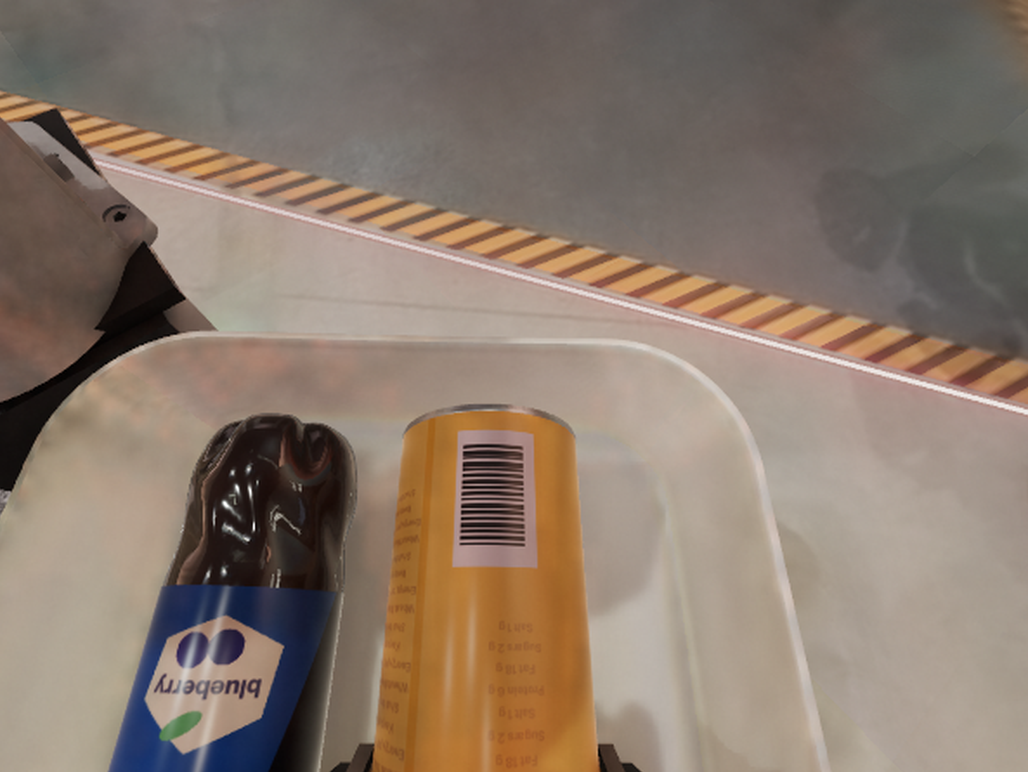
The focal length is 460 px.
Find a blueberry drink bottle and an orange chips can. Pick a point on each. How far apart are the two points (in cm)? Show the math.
Blueberry drink bottle: pixel (184, 738), depth: about 13.6 cm
Orange chips can: pixel (484, 575), depth: about 13.2 cm
Gap across the image: about 10.0 cm
Depth gap = 13.6 - 13.2 = 0.4 cm
Total distance = sqrt(gap across the image^2 + depth gap^2) = sqrt(10.0^2 + 0.4^2) = 10.0 cm
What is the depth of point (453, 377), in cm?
19.8
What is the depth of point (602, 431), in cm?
23.6
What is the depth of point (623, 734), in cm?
19.1
